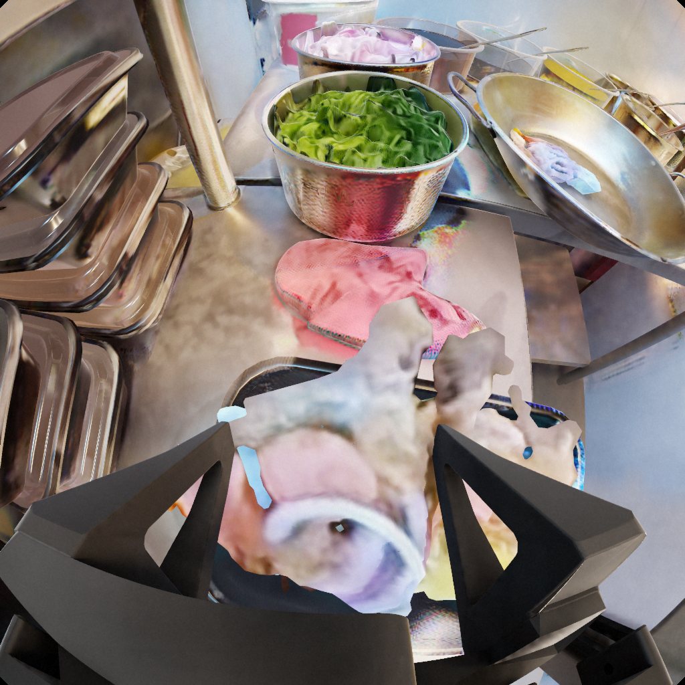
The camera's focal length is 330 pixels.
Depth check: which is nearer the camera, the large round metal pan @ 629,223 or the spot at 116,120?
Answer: the spot at 116,120
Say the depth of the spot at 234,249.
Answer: ~29.1 centimeters
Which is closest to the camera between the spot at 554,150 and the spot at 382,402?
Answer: the spot at 382,402
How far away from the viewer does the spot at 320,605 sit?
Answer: ~13.3 centimeters
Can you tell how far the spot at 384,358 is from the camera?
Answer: ~11.1 centimeters
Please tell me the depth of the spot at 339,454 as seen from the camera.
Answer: ~11.7 centimeters
